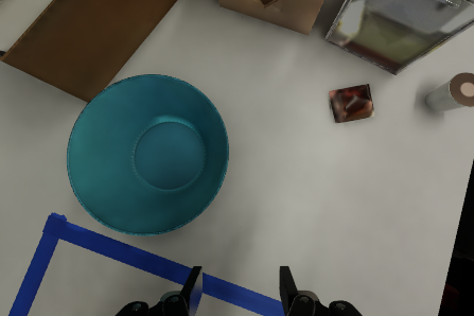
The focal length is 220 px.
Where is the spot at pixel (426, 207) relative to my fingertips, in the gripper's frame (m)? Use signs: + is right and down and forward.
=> +0.244, -0.026, +0.118
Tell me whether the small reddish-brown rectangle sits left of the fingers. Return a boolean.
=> False
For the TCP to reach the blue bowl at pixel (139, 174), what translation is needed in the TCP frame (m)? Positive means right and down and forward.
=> -0.142, -0.069, +0.124
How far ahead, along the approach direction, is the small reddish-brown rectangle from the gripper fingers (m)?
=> 0.115
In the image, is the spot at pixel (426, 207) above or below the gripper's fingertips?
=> Above
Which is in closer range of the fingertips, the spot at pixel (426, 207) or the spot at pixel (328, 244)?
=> spot at pixel (328, 244)
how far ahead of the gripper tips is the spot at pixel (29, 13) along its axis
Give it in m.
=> 0.013
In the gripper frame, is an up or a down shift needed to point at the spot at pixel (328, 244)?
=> down
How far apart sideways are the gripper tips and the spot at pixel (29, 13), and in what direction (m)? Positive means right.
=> -0.189
